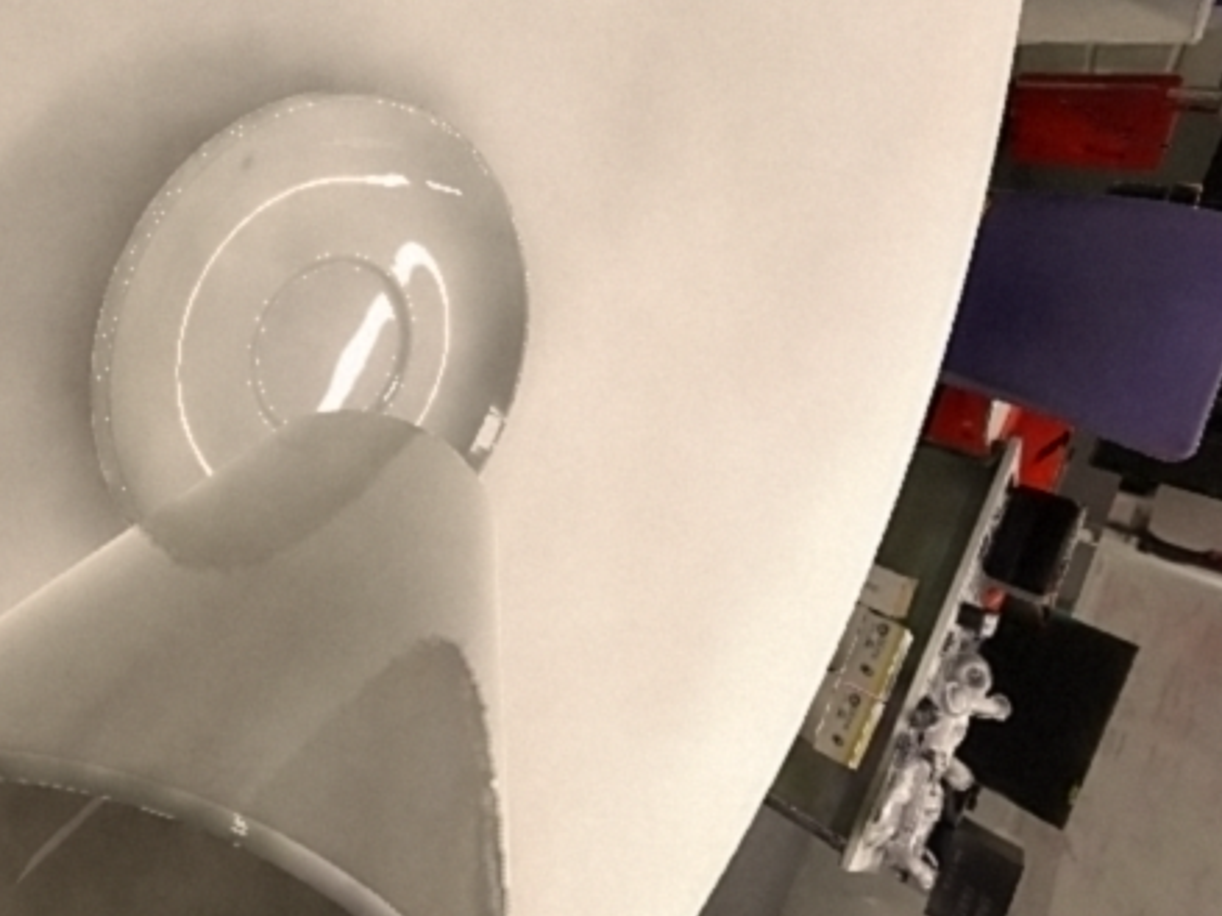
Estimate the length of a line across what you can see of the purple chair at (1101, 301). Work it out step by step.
Physical size ≈ 45.4 cm
Opposite edges: (1062, 422), (1136, 198)
Apparent size = √((1136 − 1062)² + (422 − 198)²) = 236 px
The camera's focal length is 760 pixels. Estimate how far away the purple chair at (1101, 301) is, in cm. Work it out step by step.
Depth = focal length × physical size ÷ apparent size = 760 × 45.4 ÷ 236 = 146.2 cm
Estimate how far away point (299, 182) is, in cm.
19.9
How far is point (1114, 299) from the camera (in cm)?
144.5
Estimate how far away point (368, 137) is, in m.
0.205
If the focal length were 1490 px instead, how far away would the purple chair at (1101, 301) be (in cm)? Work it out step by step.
Depth = focal length × physical size ÷ apparent size = 1490 × 45.4 ÷ 236 = 286.6 cm
